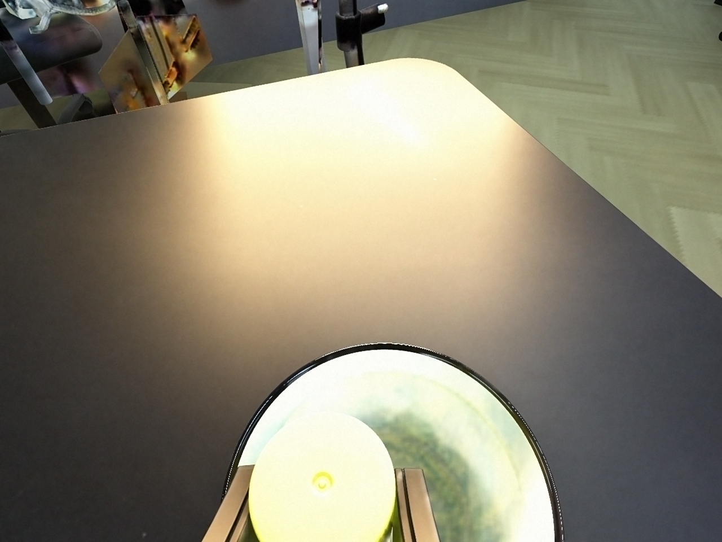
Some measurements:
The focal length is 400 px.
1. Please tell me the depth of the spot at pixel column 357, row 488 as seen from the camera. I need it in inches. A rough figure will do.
Roughly 3 in
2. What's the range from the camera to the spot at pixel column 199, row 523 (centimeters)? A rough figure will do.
Roughly 19 cm
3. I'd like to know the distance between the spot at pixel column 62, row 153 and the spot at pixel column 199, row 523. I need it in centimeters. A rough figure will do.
Roughly 34 cm
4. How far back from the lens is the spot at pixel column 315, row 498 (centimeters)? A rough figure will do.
Roughly 8 cm
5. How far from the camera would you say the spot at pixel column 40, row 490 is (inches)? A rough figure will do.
Roughly 8 in
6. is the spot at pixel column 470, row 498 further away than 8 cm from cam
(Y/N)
Y
